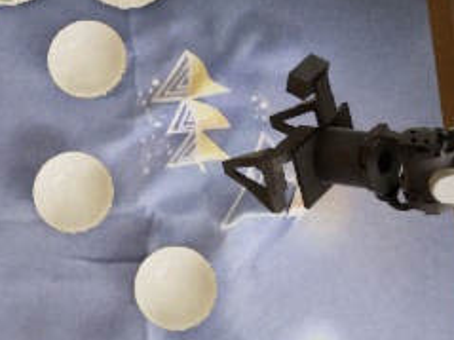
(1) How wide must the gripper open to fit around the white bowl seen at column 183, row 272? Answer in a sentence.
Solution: The breadth of the white bowl seen at column 183, row 272 is about 0.09 m.
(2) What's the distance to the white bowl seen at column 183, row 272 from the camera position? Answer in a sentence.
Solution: The scene depth at the white bowl seen at column 183, row 272 is 1.80 m.
